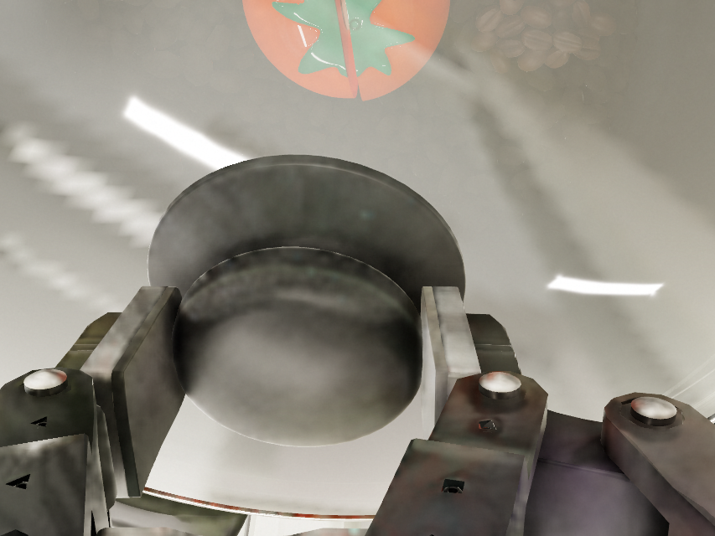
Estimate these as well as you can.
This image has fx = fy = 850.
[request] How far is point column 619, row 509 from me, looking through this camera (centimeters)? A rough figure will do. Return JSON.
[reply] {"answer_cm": 10}
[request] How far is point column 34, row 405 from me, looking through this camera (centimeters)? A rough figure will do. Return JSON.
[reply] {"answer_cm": 11}
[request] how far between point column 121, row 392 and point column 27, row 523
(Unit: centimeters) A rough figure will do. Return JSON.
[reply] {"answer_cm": 4}
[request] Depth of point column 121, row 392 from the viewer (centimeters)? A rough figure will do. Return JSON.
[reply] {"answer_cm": 12}
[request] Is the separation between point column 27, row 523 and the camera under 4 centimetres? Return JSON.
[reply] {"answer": false}
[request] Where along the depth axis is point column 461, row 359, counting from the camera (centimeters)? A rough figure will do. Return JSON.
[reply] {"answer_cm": 12}
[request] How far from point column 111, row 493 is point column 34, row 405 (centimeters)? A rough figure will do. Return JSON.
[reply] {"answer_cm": 2}
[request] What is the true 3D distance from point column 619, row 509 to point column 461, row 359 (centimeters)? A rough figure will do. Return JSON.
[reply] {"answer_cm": 3}
